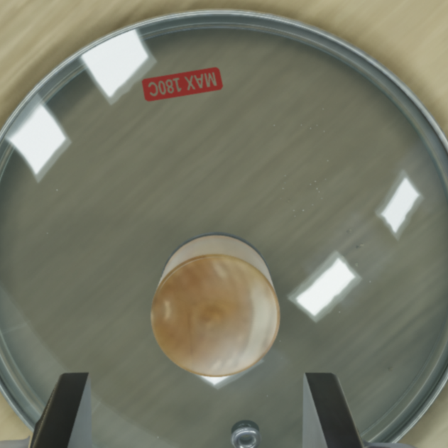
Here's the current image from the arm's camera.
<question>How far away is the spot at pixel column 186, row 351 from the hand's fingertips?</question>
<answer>2.0 inches</answer>
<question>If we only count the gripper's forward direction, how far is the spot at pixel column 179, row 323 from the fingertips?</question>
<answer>2.0 inches</answer>
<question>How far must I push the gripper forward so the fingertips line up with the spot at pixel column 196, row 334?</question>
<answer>1.9 inches</answer>
